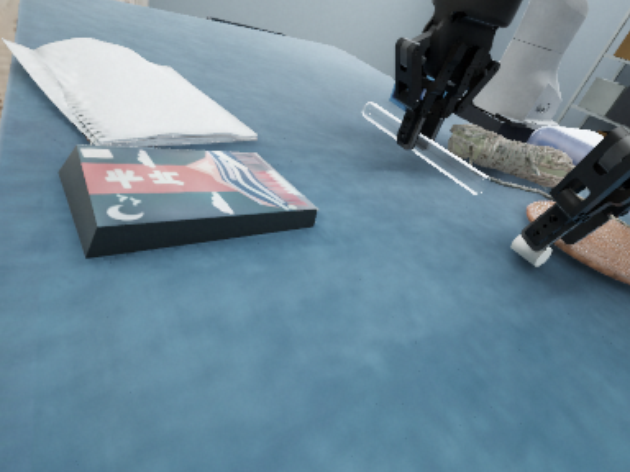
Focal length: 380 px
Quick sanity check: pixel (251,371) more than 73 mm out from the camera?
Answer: Yep.
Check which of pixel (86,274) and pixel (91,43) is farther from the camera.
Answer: Pixel (91,43).
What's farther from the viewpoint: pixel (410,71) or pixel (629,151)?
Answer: Pixel (410,71).
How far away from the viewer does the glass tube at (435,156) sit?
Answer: 402 mm.
